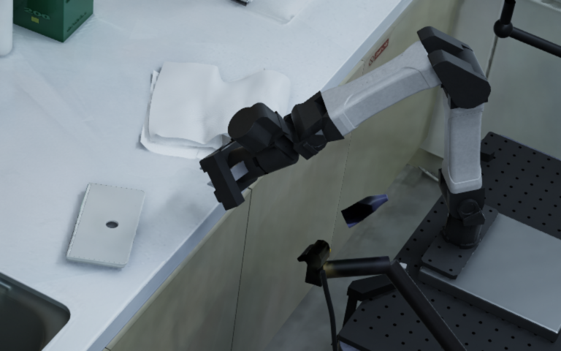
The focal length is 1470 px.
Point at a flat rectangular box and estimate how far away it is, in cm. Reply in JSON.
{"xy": [93, 243], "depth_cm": 240.2}
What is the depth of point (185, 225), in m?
2.489
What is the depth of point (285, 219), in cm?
297.8
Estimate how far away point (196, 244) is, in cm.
252.2
